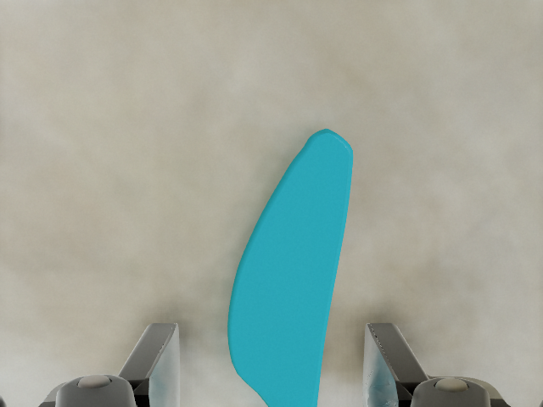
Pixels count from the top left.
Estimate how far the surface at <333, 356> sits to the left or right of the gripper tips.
About 0.015 meters right.
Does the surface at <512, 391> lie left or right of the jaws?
right
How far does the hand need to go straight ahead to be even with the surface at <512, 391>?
About 0.010 meters, forward only.
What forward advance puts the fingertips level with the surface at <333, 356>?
Roughly 0.006 meters.
